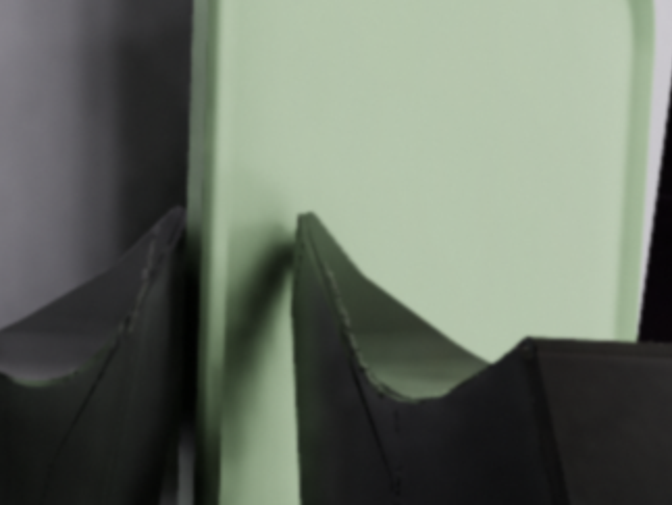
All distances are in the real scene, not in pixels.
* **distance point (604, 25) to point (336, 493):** 33.8 cm.
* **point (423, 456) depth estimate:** 5.3 cm.
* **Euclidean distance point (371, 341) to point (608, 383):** 5.3 cm.
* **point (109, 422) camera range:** 8.2 cm.
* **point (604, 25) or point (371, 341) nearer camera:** Point (371, 341).
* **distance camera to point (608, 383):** 3.6 cm.
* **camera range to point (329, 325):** 9.8 cm.
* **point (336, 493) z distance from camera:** 9.1 cm.
